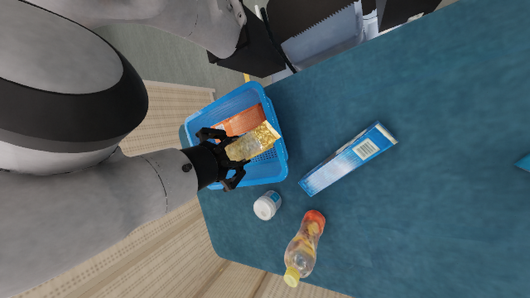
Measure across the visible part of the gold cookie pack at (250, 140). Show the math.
Real size ≈ 5.4 cm
Opposite edges: (245, 133), (259, 153)
Apparent size = √((259 - 245)² + (153 - 133)²) = 24 px
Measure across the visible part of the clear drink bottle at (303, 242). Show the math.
Real size ≈ 6.4 cm
Opposite edges: (291, 240), (317, 246)
Apparent size = √((317 - 291)² + (246 - 240)²) = 27 px
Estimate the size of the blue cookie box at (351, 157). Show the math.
Real size ≈ 23.9 cm
Opposite edges: (306, 192), (388, 130)
Apparent size = √((388 - 306)² + (192 - 130)²) = 103 px
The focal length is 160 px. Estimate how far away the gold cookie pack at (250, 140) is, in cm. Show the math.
Distance from the camera = focal length × real size / apparent size = 160 × 5.4 / 24 = 36.0 cm
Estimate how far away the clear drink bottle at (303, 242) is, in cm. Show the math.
Distance from the camera = focal length × real size / apparent size = 160 × 6.4 / 27 = 37.9 cm
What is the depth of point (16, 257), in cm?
10.8
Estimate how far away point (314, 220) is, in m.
0.452
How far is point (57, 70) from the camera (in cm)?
9.1
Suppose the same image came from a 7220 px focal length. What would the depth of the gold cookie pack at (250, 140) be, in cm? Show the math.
Distance from the camera = focal length × real size / apparent size = 7220 × 5.4 / 24 = 1624.5 cm
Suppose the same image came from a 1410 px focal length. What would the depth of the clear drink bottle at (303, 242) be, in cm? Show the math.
Distance from the camera = focal length × real size / apparent size = 1410 × 6.4 / 27 = 334.2 cm
